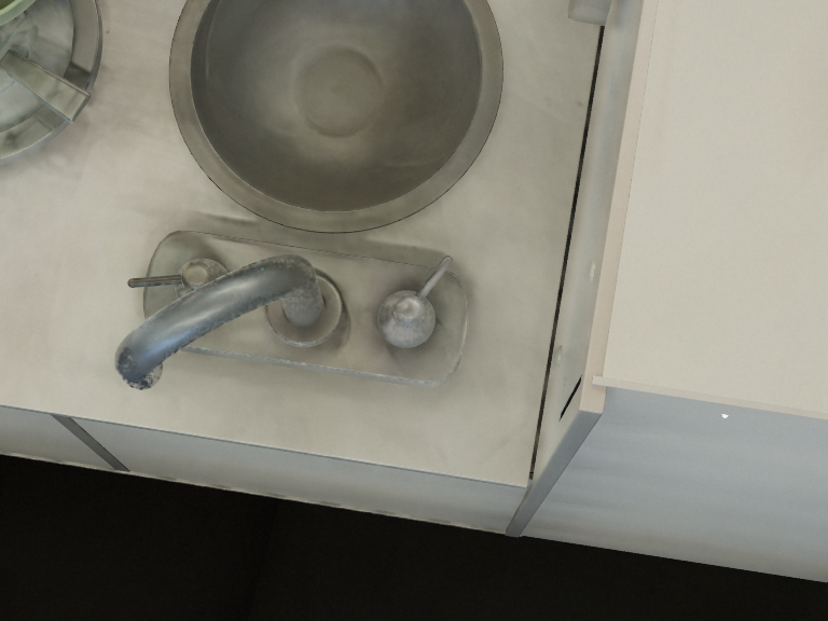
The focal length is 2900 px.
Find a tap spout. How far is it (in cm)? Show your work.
Pixel: (211, 309)
Edges: (114, 359), (317, 279)
Span in pixels = sqrt((317 - 114)^2 + (359 - 279)^2) = 218 px
Real span: about 9.7 cm
Depth = focal length * real span / span in pixels = 2900 * 9.7 / 218 = 129.0 cm
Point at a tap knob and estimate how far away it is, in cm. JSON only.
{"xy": [400, 314], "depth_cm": 135.3}
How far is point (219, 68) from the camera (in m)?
1.467
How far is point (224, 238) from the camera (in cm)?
141.0
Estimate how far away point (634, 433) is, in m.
1.160
